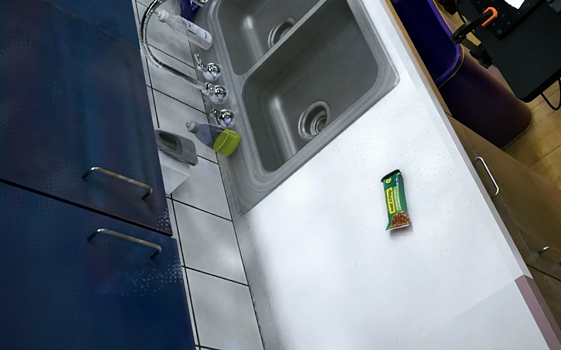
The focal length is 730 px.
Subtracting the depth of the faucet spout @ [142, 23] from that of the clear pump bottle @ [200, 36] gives 1.0 ft.
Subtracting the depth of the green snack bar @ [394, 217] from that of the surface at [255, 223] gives 1.1 ft.
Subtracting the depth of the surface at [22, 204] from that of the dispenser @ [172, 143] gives 2.7 ft.
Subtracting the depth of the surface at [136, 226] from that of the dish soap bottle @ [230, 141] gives 3.1 ft.
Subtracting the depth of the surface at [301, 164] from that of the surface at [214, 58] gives 1.4 ft.
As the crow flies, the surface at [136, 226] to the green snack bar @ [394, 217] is 2.1 ft.
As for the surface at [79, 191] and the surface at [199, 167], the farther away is the surface at [199, 167].
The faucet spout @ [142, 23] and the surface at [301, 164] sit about 1.9 ft from each other.
